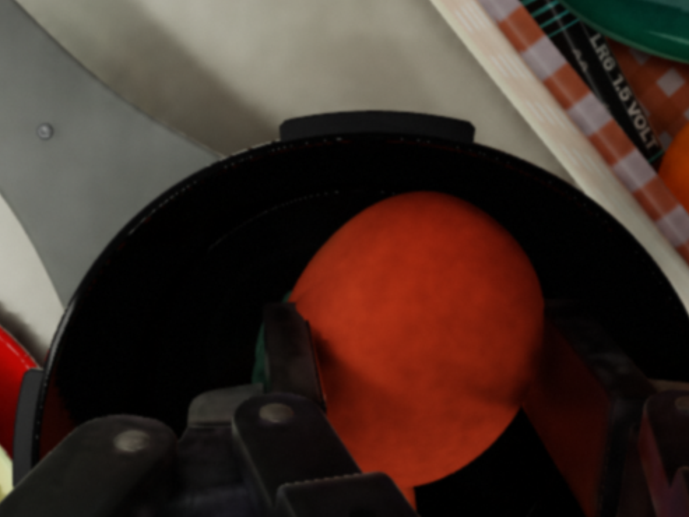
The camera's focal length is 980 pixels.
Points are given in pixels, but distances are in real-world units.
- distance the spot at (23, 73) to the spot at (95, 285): 1.5 in.
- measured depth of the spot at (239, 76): 9.4 in.
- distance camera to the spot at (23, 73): 6.5 in.
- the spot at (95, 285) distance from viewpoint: 6.4 in.
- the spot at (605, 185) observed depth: 6.9 in.
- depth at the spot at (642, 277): 6.5 in.
